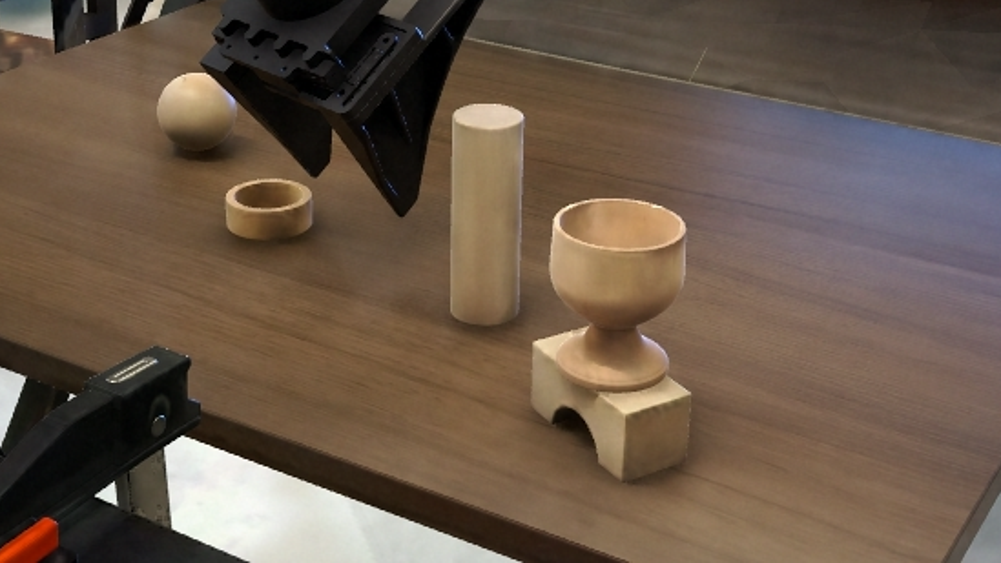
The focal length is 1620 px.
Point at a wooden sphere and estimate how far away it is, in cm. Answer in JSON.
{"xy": [183, 108], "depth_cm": 83.9}
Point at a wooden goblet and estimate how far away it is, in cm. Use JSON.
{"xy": [626, 243], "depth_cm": 59.4}
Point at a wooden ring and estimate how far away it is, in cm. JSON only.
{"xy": [256, 217], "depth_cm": 75.4}
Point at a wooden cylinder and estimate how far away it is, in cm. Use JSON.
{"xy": [476, 148], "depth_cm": 65.3}
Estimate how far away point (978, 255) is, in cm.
75.6
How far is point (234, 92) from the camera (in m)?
0.738
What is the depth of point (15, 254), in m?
0.742
